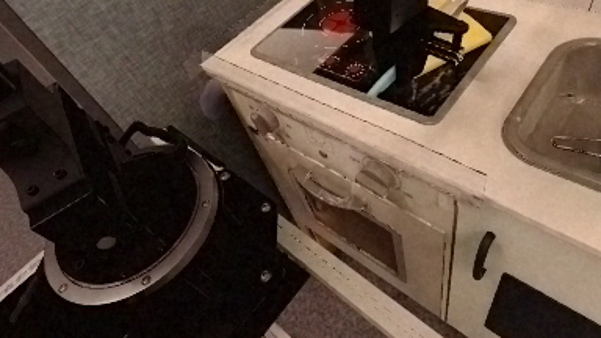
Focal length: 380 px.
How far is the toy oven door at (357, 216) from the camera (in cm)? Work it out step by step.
True span ≈ 34.5 cm
Opposite edges: (258, 148), (442, 274)
Span in pixels = √((442 − 258)² + (274 − 148)²) = 223 px
Distance from the camera = focal length × true span ÷ span in pixels = 380 × 34.5 ÷ 223 = 58.8 cm
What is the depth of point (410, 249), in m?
0.518
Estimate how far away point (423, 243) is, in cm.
47.5
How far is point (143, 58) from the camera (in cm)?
54.7
